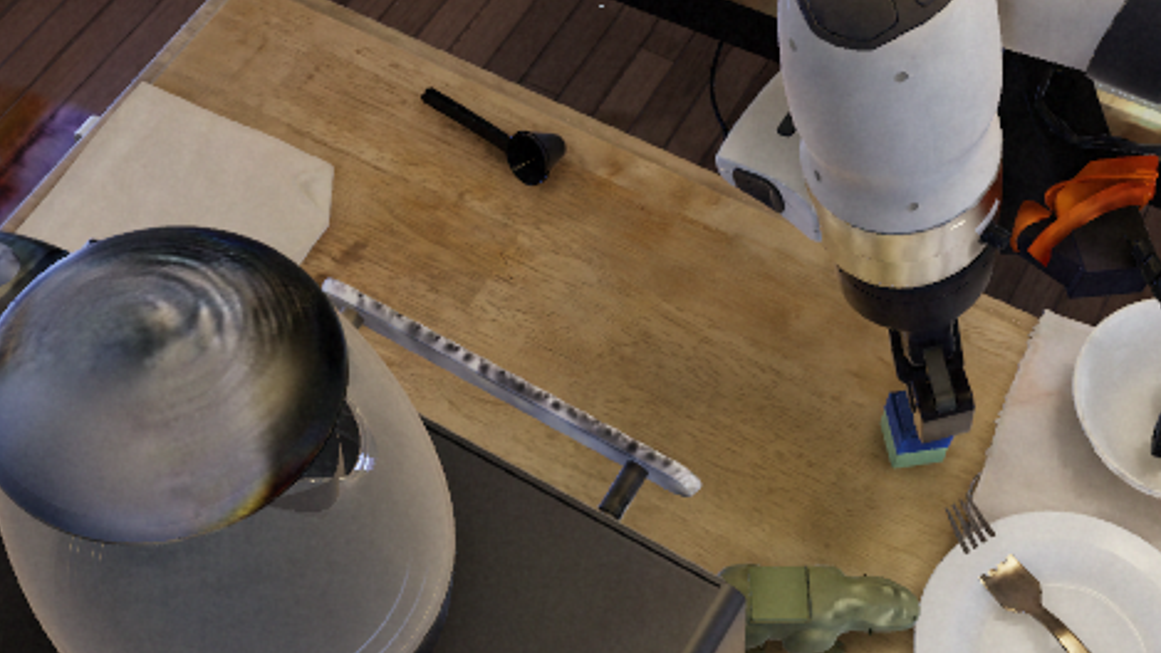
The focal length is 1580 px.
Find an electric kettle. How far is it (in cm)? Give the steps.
Pixel: (162, 382)
Edges: (5, 545), (398, 382)
Span in the image = √((398 − 5)² + (545 − 382)²) = 425 px
Real span ≈ 13.6 cm
Distance = focal length × real span ÷ span in the image = 1580 × 13.6 ÷ 425 = 50.6 cm
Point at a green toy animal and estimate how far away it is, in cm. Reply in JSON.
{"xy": [815, 612], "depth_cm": 83.9}
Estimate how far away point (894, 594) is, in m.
0.861
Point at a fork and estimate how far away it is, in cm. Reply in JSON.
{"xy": [1018, 599], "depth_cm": 88.8}
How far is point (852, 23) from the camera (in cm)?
56.8
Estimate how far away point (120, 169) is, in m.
1.008
